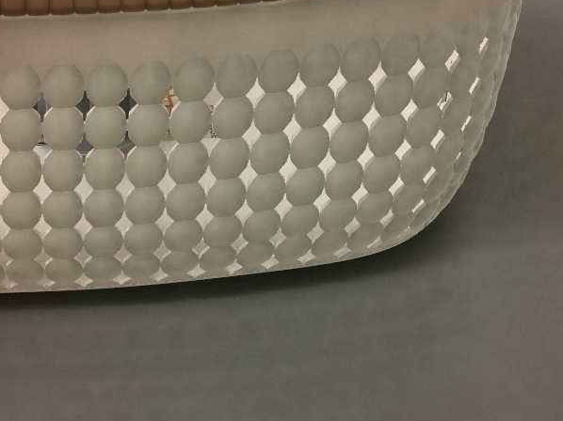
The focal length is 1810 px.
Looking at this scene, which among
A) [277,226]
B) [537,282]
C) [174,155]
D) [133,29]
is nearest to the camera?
[133,29]

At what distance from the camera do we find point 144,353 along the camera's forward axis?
23.11 inches

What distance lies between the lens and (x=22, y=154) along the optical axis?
532 millimetres

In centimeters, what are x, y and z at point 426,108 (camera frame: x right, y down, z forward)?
(4.5, -3.1, 55.7)

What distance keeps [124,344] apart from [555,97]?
20.7 cm

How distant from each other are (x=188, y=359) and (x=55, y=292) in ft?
0.175

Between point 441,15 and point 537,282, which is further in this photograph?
point 537,282

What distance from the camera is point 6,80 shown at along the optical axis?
510mm

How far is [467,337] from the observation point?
0.600 meters

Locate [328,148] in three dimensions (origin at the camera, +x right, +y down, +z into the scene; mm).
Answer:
(14, -19, 555)

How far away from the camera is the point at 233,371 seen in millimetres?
584

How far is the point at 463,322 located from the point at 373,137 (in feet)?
0.274

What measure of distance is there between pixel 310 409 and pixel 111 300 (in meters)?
0.080

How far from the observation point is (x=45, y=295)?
60.3 cm

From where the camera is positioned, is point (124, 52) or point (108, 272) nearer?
point (124, 52)

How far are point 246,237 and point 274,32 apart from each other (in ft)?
0.290

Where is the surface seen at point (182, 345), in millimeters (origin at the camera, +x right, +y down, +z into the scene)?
(-32, 44, 591)

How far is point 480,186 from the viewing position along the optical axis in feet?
2.147

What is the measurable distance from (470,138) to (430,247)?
0.197 feet

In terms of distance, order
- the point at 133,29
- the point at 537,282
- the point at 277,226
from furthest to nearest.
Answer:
the point at 537,282
the point at 277,226
the point at 133,29

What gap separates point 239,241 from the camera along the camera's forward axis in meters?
0.622

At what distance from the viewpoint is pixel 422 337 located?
0.599 m

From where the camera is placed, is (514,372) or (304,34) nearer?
(304,34)
